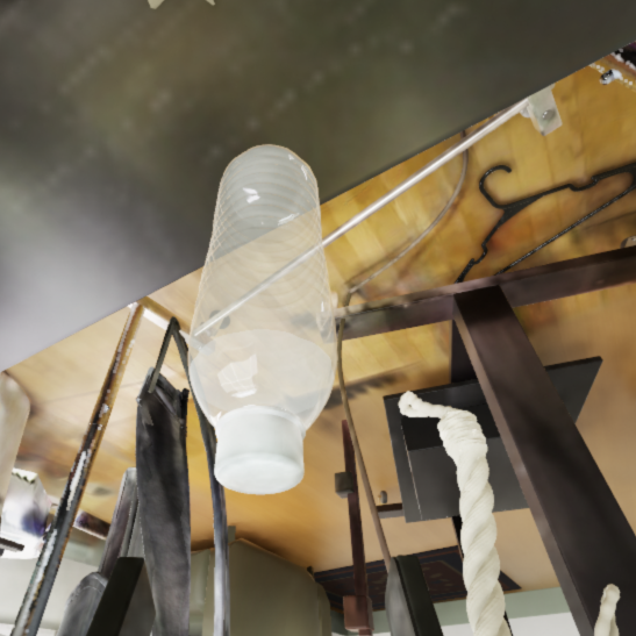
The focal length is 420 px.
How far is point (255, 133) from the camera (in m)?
0.25
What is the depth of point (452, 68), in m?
0.23
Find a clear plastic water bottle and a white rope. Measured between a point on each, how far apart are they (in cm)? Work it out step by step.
Clear plastic water bottle: at (266, 231), depth: about 18.2 cm
White rope: at (484, 627), depth: about 13.7 cm
Offset across the image: about 15.8 cm
Depth offset = 18.2 - 13.7 = 4.5 cm
Total distance = sqrt(offset across the image^2 + depth offset^2) = sqrt(15.8^2 + 4.5^2) = 16.4 cm
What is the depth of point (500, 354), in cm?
70.5
